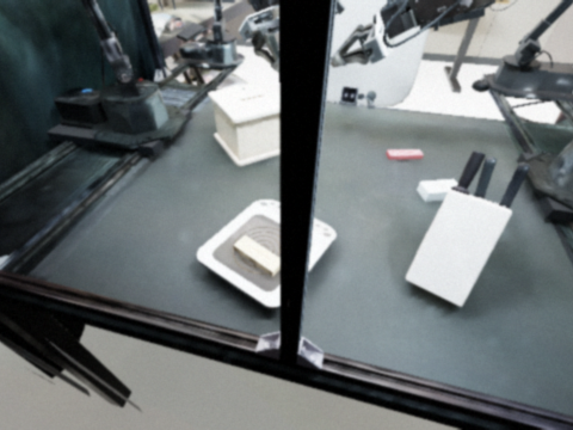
Which lies at the greater depth: the black-handled knife @ (518, 178) or the wooden box @ (259, 130)?
(1) the black-handled knife
(2) the wooden box
(2)
Which is farther away in this picture, the spot at (26, 210) or the rectangular block @ (248, 245)?
(1) the rectangular block @ (248, 245)
(2) the spot at (26, 210)
(2)
What's the spatial distance between the white knife block @ (461, 240) and the wooden box @ (259, 130)?
(1) 422 mm
(2) 301 mm
(3) 592 mm
(1)
Would you say the white knife block @ (461, 240) is behind the spot at (351, 127), depth-wise, from the camera's view?
(1) Yes
(2) No
(2)
From the camera, how far is the toy kitchen knife @ (487, 164)?
(1) 100 mm
(2) 746 mm
(3) 195 mm
(4) 382 mm
(4)
distance camera the spot at (6, 289)
(1) 4386 mm
(2) 2012 mm
(3) 424 mm
(4) 923 mm
(3)
